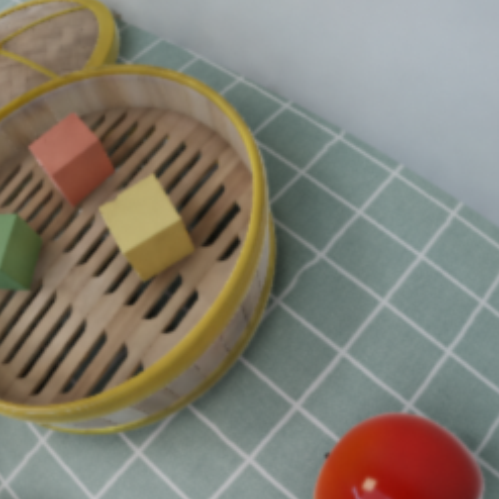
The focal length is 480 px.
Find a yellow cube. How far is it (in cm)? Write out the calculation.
Position in the image: (152, 247)
Opposite edges: (125, 191), (169, 265)
Size in pixels = √((169 - 125)² + (265 - 191)²) = 86 px
Actual size ≈ 4.5 cm
Depth = focal length · actual size / size in pixels = 480 · 4.5 / 86 = 25.1 cm
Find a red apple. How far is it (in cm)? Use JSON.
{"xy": [405, 487], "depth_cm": 16.5}
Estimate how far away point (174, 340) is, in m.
0.240
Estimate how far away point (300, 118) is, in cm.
32.7
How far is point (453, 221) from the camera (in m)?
0.293
